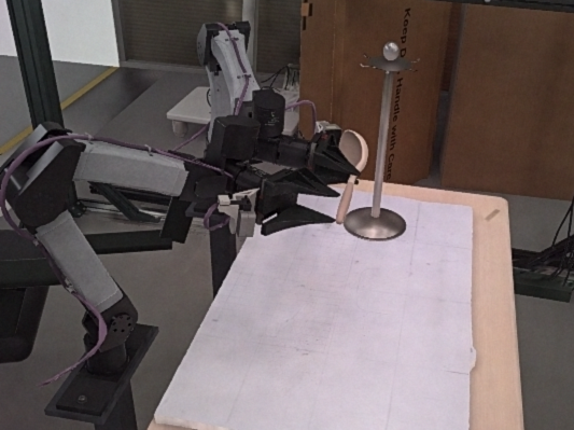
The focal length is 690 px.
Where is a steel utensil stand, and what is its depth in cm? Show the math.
Pixel: (385, 220)
Edges: (372, 241), (389, 42)
Span in pixels = √((389 − 372)² + (241 − 42)²) = 200 px
True span ≈ 44.4 cm
Distance from the camera = focal length × true span / span in pixels = 690 × 44.4 / 200 = 153.2 cm
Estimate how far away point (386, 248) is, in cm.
152.5
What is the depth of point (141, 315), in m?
2.28
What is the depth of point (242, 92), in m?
1.29
